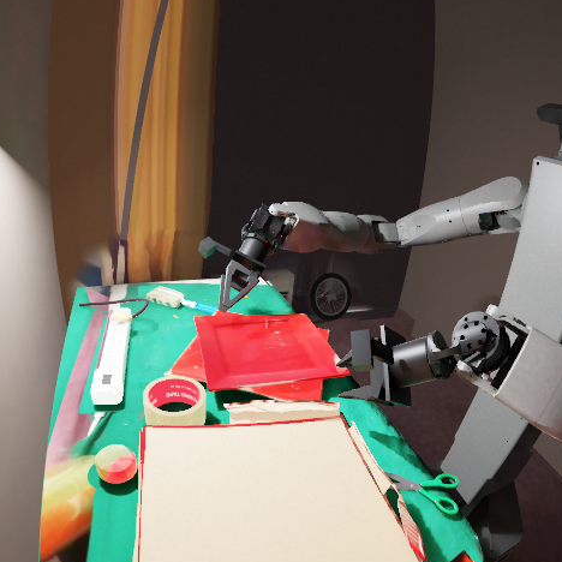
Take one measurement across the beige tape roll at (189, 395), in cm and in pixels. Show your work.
True size ≈ 8.8 cm
Opposite edges: (142, 400), (205, 400)
Size in pixels = 205 − 142 = 63 px
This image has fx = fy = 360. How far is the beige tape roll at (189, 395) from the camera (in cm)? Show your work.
Distance = focal length × true size ÷ size in pixels = 360 × 8.8 ÷ 63 = 50.3 cm
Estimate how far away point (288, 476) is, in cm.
34.7
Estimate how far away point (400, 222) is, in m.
0.96
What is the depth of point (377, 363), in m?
0.44
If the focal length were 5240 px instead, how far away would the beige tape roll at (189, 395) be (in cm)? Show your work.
Distance = focal length × true size ÷ size in pixels = 5240 × 8.8 ÷ 63 = 731.9 cm
